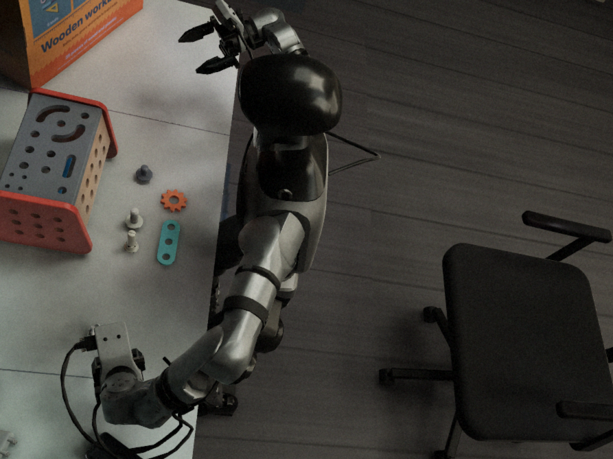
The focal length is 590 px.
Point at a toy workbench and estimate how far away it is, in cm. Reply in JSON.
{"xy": [42, 203], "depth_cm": 97.9}
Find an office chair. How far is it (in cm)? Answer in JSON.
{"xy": [522, 392], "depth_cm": 157.2}
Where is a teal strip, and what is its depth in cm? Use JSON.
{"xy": [172, 250], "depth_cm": 118.6}
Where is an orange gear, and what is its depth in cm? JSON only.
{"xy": [168, 196], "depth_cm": 123.6}
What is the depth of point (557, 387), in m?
1.615
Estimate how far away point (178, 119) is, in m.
1.347
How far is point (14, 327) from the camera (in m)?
1.030
